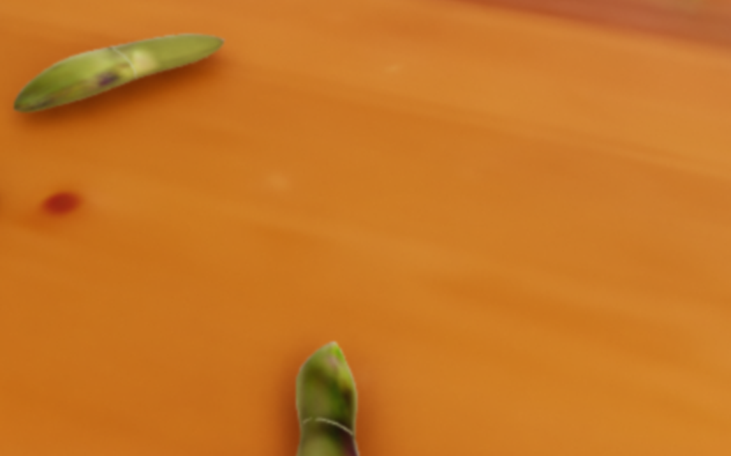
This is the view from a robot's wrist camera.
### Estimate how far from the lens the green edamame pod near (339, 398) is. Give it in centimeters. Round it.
It's about 18 cm away.

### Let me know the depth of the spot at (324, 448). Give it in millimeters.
173 mm from the camera.

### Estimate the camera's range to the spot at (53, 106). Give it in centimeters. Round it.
Maybe 25 cm.

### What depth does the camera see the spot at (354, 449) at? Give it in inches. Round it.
I'd estimate 7 in.

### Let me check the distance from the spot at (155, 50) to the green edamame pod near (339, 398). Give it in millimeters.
Roughly 117 mm.

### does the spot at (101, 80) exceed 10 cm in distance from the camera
yes

